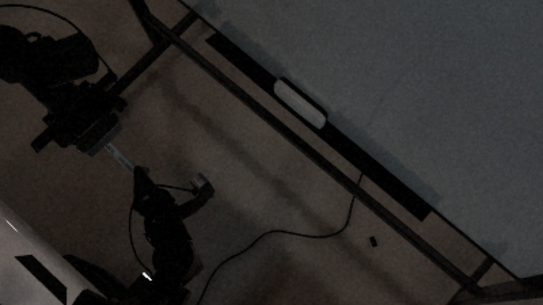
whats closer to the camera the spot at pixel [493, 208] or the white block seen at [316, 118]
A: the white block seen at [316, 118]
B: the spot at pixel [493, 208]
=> B
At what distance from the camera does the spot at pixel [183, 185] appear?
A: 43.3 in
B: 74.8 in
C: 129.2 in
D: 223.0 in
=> B
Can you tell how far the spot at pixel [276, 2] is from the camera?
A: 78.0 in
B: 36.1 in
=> B
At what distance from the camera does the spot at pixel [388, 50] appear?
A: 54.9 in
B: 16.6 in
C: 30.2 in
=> C
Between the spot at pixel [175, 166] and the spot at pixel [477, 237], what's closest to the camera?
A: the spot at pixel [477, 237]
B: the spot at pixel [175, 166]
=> A
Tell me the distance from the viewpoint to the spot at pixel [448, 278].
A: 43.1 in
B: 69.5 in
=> B
